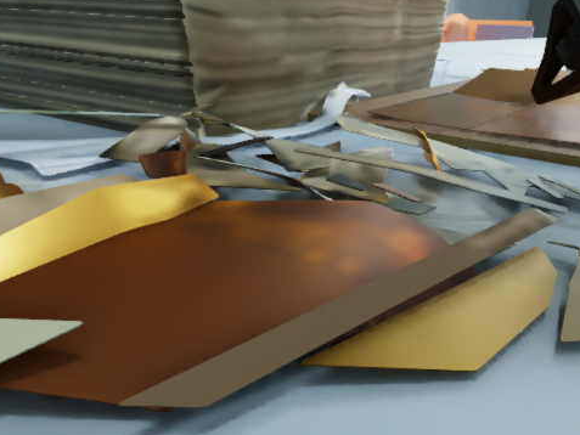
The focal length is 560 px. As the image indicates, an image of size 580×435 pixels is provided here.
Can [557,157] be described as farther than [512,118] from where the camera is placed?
No

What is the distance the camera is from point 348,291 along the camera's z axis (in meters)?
0.164

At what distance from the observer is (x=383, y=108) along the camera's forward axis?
0.461 m

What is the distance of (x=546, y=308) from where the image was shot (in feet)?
0.561

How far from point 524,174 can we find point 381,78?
29.4 centimetres

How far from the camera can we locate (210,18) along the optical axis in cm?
35.0

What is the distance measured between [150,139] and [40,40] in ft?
0.769

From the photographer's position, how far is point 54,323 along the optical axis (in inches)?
4.78

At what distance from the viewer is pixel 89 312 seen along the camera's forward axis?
0.138 meters

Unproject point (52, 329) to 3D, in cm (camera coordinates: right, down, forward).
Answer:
(-5.1, 2.4, 12.0)

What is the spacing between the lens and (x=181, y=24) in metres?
0.335

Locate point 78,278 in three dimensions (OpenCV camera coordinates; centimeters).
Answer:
(-5.5, 1.6, 14.6)

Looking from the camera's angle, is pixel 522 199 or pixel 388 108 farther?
pixel 388 108

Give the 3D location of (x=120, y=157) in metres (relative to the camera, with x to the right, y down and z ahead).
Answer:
(-0.069, -0.025, 0.230)

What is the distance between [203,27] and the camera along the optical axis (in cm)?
34.6

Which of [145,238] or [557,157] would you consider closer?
[145,238]

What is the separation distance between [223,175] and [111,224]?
0.257 ft

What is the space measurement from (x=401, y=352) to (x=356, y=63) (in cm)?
40.5

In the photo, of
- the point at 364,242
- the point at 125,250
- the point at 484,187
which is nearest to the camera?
the point at 125,250

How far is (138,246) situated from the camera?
161mm

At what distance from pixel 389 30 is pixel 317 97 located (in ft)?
0.442

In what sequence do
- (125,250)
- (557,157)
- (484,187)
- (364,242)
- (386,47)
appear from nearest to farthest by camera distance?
(125,250)
(364,242)
(484,187)
(557,157)
(386,47)

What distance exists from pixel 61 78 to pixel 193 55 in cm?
13.2
